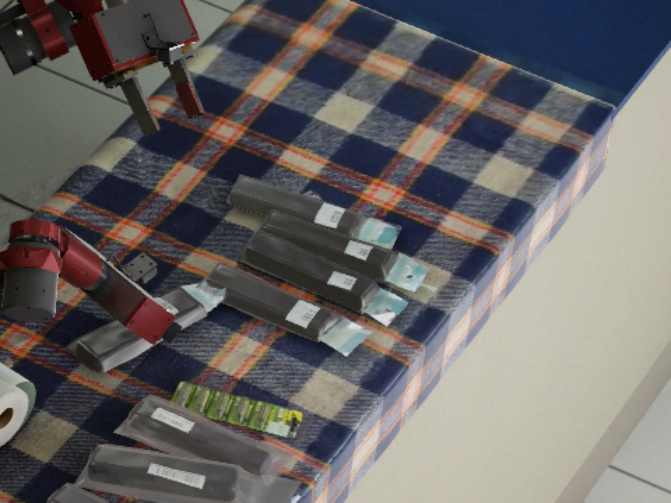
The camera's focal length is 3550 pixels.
- Find the depth of the packaged remote at (295, 268). In feet, please. A rough figure will do. Just the number.
= 14
- How do the bagged remote at (160, 433) and the spot at pixel (537, 87) compare, which is closer to the camera?
= bagged remote at (160, 433)
- Please verify whether the lens is less than 9.8 feet from the spot at pixel (276, 425). Answer yes or no.
= no
- camera to the spot at pixel (503, 105) distance pls
In feet, please. A rough figure will do. Just the number.
= 15
